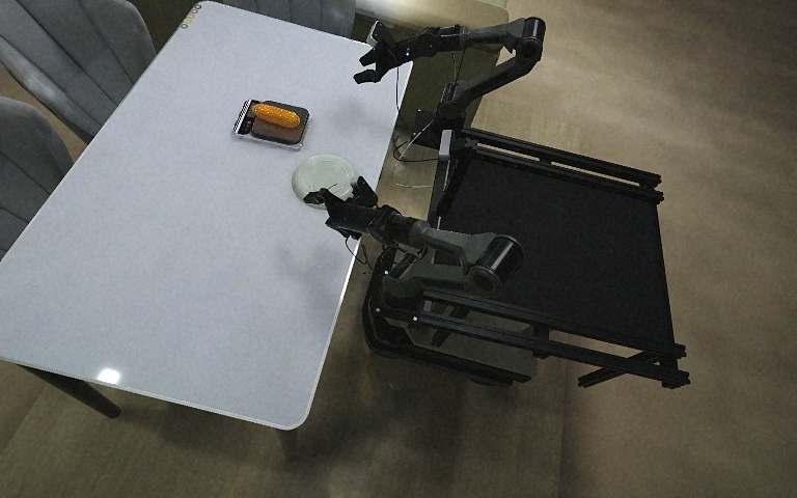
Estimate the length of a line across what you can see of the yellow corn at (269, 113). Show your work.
Real span ≈ 13.7 cm
Opposite edges: (252, 108), (299, 122)
Span in the image = √((299 − 252)² + (122 − 108)²) = 49 px
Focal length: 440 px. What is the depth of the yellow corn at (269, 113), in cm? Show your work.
Depth = focal length × real span / span in the image = 440 × 13.7 / 49 = 123.0 cm
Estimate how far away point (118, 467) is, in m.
1.470
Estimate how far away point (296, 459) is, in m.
1.541
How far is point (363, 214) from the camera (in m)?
0.907
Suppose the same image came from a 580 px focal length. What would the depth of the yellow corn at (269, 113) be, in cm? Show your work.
Depth = focal length × real span / span in the image = 580 × 13.7 / 49 = 162.2 cm
